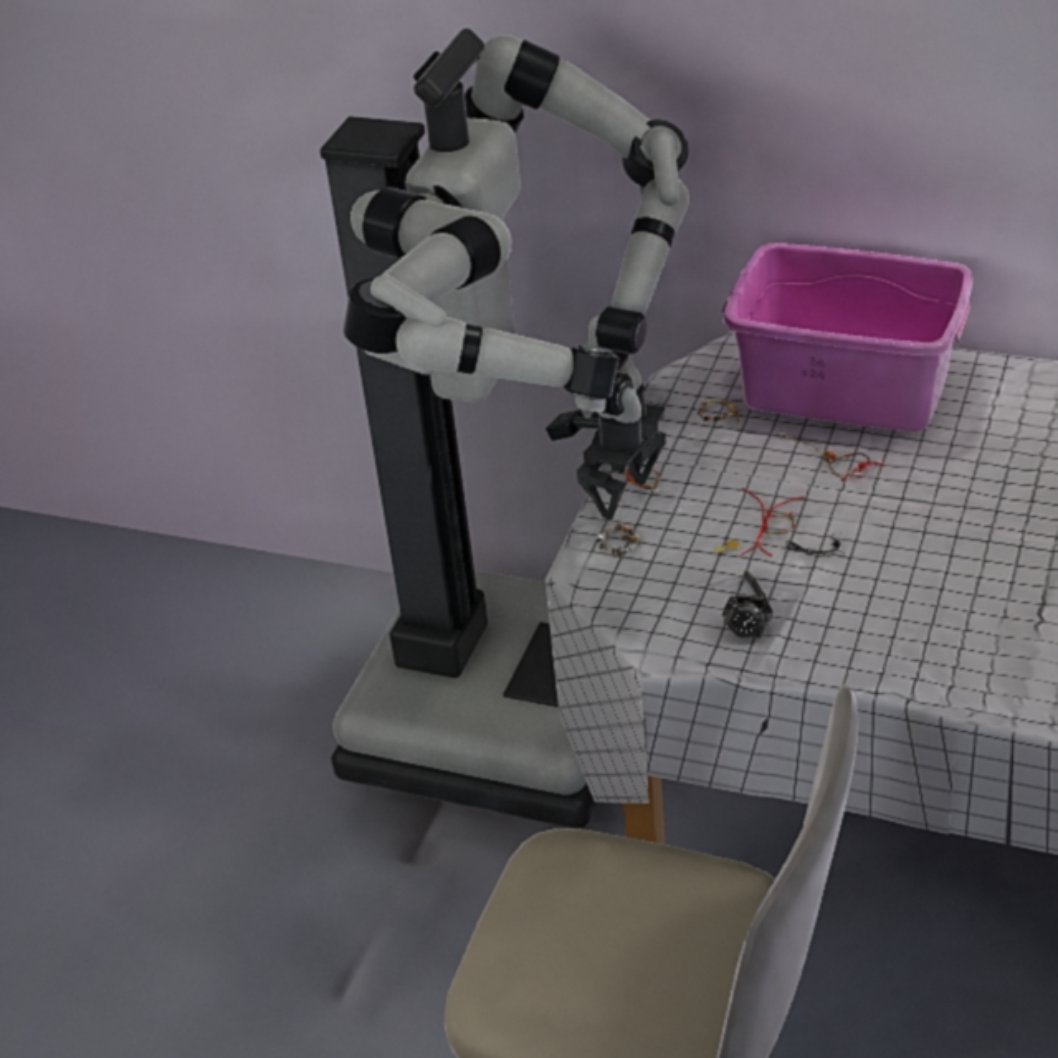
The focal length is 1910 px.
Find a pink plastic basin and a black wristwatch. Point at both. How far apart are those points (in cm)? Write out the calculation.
Pink plastic basin: at (868, 352), depth ~ 290.9 cm
Black wristwatch: at (741, 612), depth ~ 264.7 cm
Offset across the image ~ 44.4 cm
Depth offset = 290.9 - 264.7 = 26.2 cm
Total distance = sqrt(offset across the image**2 + depth offset**2) = sqrt(44.4**2 + 26.2**2) = 51.6 cm
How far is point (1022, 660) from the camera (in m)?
2.58
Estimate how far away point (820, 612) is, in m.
2.70
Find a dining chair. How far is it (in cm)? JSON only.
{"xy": [571, 962], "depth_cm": 258.3}
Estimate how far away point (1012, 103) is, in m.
2.89
